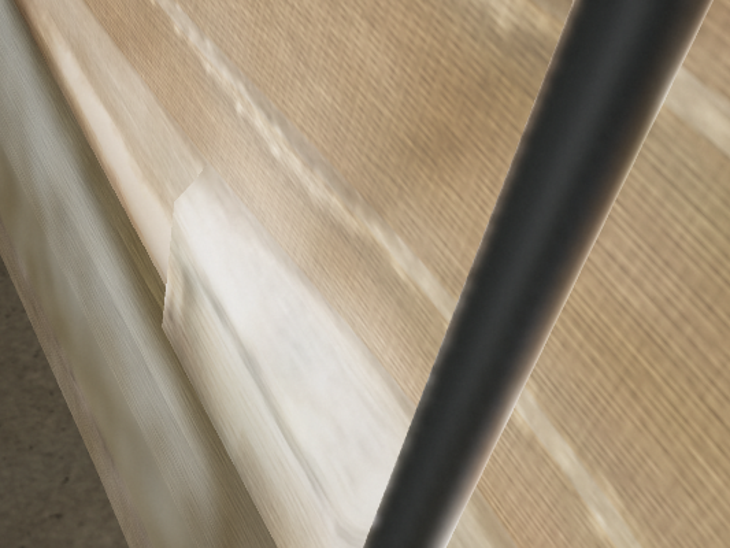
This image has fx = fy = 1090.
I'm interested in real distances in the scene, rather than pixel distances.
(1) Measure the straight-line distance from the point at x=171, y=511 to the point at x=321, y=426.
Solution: 30.3 centimetres
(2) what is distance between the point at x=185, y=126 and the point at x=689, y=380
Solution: 29.1 centimetres
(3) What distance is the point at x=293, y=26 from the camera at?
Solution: 37.3 centimetres
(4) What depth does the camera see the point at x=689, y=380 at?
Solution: 25.2 centimetres
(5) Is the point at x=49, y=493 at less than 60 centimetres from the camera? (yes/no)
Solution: no
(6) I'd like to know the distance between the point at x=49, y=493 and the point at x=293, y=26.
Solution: 115.3 centimetres
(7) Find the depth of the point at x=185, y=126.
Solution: 48.3 centimetres
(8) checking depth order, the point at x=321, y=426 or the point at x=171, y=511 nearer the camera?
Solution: the point at x=321, y=426
